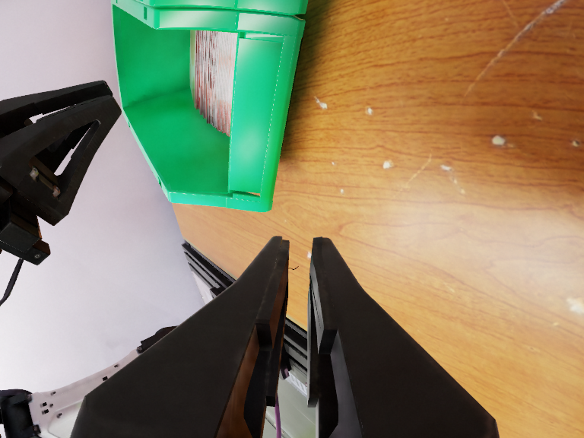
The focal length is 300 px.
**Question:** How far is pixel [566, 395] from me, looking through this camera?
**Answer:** 3 inches

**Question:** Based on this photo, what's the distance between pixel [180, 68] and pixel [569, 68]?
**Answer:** 11 inches

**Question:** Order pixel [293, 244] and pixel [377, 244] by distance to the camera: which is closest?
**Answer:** pixel [377, 244]

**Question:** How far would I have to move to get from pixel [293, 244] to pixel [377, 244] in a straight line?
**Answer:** 4 inches

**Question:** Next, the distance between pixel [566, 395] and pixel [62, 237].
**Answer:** 29 inches

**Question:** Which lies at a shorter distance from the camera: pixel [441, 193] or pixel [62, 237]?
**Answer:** pixel [441, 193]

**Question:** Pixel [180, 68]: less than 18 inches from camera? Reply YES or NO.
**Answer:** YES

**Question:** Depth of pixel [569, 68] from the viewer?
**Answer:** 2 inches

